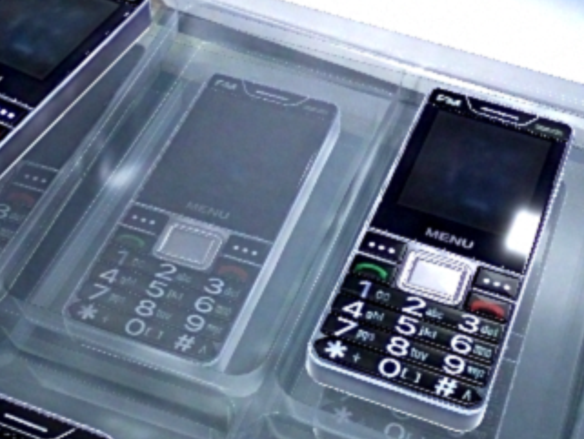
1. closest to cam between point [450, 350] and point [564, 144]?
Point [450, 350]
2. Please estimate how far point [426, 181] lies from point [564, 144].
4.9 centimeters
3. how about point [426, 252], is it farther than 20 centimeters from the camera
Yes
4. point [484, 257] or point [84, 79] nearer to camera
Point [484, 257]
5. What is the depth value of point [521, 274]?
29.5 centimeters
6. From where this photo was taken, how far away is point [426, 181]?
31.8 centimeters
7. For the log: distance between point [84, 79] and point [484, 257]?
15.1 centimeters
